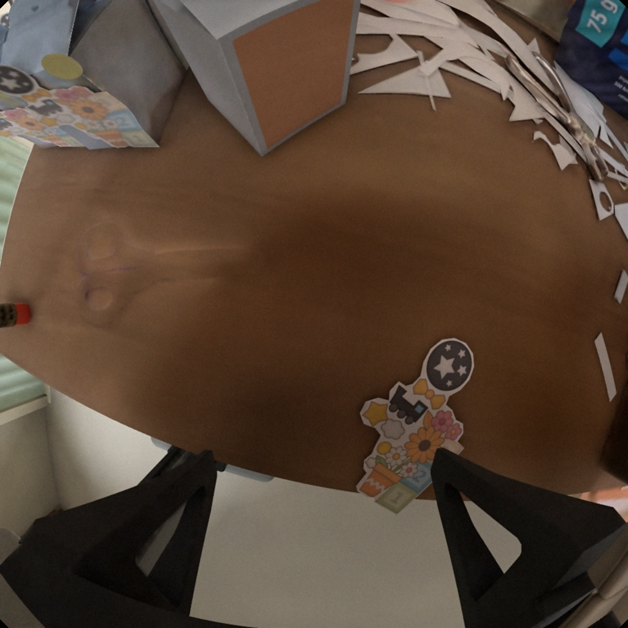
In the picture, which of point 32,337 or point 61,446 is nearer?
point 32,337

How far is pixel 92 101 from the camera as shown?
0.095 metres

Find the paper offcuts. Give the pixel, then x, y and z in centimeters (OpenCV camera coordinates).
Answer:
(526, 110), at (15.6, -15.0, 14.7)

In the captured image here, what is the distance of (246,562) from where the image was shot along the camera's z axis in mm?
1122

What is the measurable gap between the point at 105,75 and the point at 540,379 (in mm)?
304

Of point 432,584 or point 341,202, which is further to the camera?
point 432,584

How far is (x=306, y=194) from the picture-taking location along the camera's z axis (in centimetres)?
15.5

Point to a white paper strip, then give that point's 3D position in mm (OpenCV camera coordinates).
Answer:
(612,390), at (248, 64, 157)

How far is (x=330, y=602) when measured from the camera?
1.136 m

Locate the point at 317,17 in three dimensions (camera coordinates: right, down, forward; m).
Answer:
(0.001, -0.110, 0.073)

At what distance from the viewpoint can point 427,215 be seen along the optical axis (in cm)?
15.5

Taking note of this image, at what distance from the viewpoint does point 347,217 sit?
0.155 metres

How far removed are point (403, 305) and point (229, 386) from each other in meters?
0.105

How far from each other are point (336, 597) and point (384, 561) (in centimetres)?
39.4

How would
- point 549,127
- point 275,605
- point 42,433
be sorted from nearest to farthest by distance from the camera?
point 549,127
point 42,433
point 275,605

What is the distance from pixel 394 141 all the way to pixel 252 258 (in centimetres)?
10.7

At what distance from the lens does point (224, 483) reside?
1.098m

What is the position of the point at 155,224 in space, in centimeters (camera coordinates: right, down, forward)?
(-9.3, -5.3, 15.6)

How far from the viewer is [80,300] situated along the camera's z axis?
158 mm
